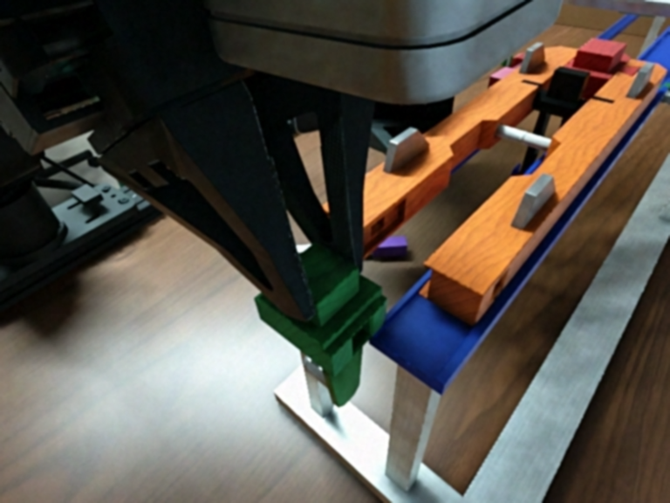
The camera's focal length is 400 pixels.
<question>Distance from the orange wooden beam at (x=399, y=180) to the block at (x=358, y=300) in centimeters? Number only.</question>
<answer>8.0</answer>
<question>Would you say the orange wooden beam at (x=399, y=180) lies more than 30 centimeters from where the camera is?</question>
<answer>Nope</answer>
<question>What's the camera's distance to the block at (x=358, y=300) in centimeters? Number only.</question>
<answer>15.0</answer>
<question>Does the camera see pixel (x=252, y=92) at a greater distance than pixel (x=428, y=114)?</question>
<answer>Nope</answer>
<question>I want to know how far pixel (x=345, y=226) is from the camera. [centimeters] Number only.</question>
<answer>13.6</answer>
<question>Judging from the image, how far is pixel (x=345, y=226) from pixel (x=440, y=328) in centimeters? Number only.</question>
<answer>6.1</answer>
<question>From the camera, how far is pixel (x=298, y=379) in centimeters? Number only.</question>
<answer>29.6</answer>
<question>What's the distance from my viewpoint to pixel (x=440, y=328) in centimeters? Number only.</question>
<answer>16.2</answer>
